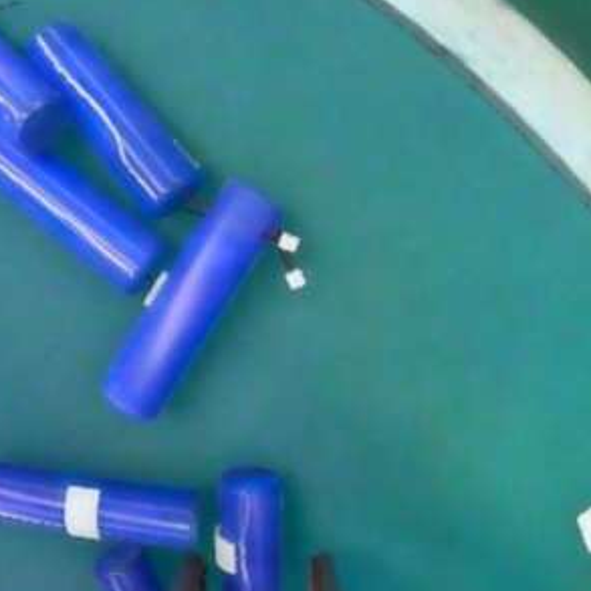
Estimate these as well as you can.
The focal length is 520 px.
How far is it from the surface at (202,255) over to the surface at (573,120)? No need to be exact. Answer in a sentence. The 3D distance between the surface at (202,255) and the surface at (573,120) comes to 13 cm.
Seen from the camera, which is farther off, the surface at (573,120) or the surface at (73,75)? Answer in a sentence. Of the surface at (573,120) and the surface at (73,75), the one with the larger depth is the surface at (573,120).
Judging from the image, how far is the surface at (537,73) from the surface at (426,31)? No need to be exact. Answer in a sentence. The segment joining the surface at (537,73) and the surface at (426,31) has a length of 4 cm.
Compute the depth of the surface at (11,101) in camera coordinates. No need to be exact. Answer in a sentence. In this image, the depth of the surface at (11,101) is roughly 11 cm.
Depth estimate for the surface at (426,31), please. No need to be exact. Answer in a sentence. Along the camera's viewing axis, the surface at (426,31) is 15 cm out.
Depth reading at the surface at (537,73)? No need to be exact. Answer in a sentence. Seen from the camera, the surface at (537,73) lies at a depth of 15 cm.
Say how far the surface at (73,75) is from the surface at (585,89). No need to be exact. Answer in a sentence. As the crow flies, the surface at (73,75) to the surface at (585,89) is 16 cm.
